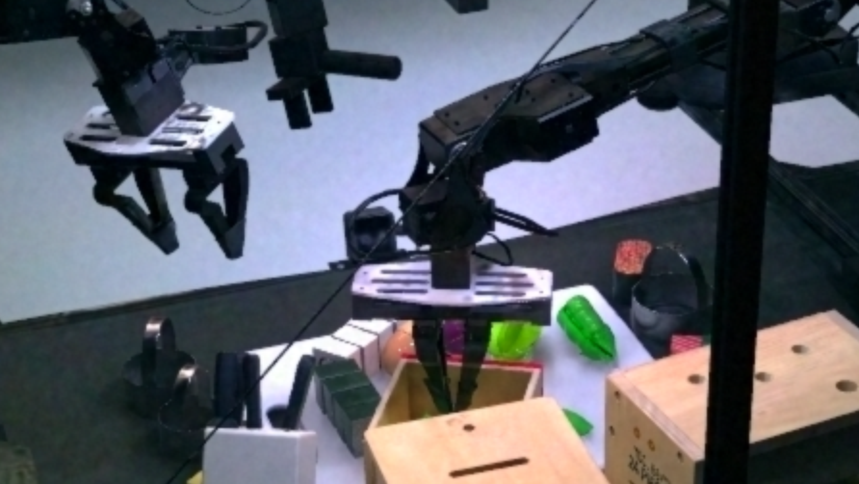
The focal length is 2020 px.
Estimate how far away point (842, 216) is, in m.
1.999
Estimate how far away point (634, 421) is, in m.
1.500
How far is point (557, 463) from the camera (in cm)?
146.1
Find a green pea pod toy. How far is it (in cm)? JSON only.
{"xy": [576, 309], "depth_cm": 178.6}
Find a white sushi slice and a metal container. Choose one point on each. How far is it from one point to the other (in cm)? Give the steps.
White sushi slice: at (361, 338), depth ≈ 174.3 cm
Metal container: at (141, 392), depth ≈ 171.2 cm
Gap in the image plane ≈ 19.1 cm
Depth gap = 174.3 - 171.2 = 3.1 cm
Straight-line distance = √(gap in the image plane² + depth gap²) = √(19.1² + 3.1²) = 19.3 cm
